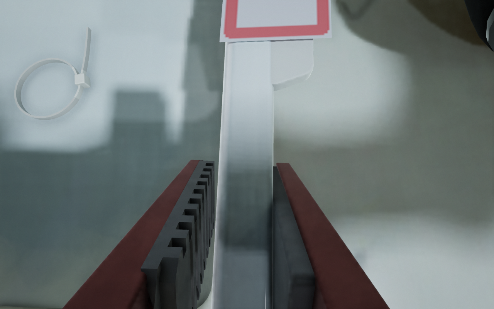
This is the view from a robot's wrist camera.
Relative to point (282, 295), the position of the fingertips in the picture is higher.
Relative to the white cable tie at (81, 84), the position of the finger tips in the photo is lower.
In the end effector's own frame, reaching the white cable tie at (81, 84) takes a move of 89 mm to the left, 28 mm up and 79 mm forward.
